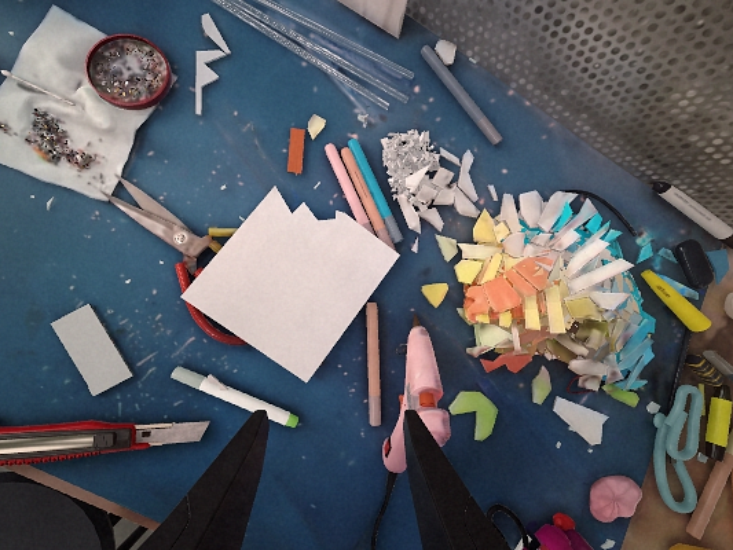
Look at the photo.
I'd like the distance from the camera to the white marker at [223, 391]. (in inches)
11.3 in.

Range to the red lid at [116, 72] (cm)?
29.7 cm.

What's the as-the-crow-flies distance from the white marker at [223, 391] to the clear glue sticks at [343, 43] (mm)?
384 mm.

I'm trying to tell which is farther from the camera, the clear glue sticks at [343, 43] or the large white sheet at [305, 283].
The clear glue sticks.

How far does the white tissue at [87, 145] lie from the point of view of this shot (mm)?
289 mm.

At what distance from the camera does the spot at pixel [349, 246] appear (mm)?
303 mm.

